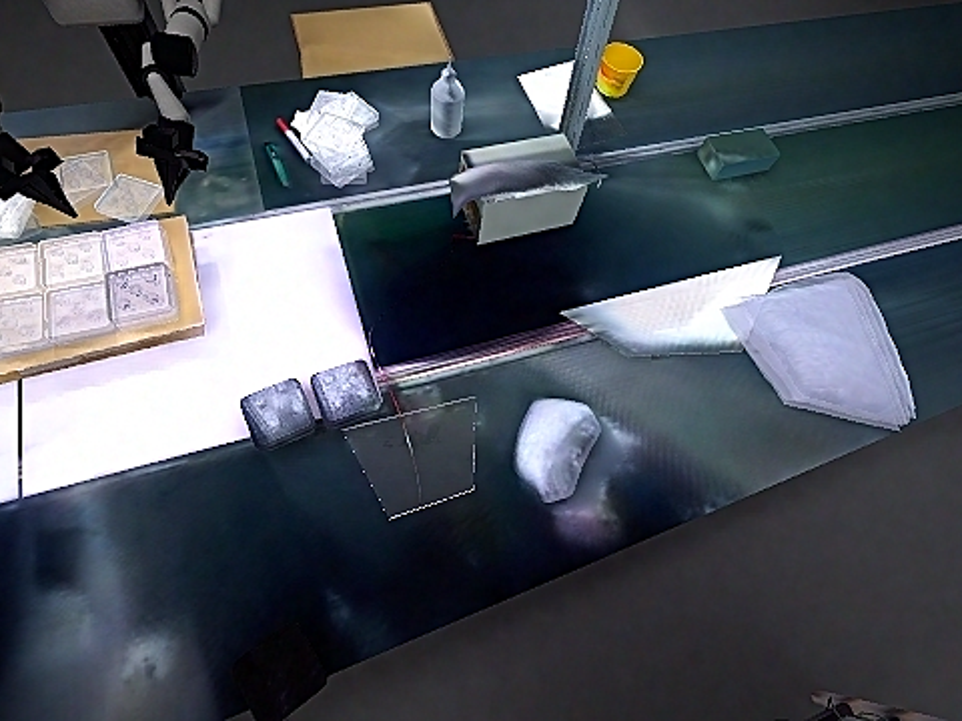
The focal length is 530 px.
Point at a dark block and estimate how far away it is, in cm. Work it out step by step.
Position in the image: (271, 419)
Edge pixels: (266, 387), (288, 442)
Span in the image = √((288 − 266)² + (442 − 387)²) = 59 px
Actual span ≈ 11.3 cm
Distance from the camera = focal length × actual span / span in the image = 530 × 11.3 / 59 = 101.5 cm
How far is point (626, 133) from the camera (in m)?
1.420
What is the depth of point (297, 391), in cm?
98.2
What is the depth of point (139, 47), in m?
1.283
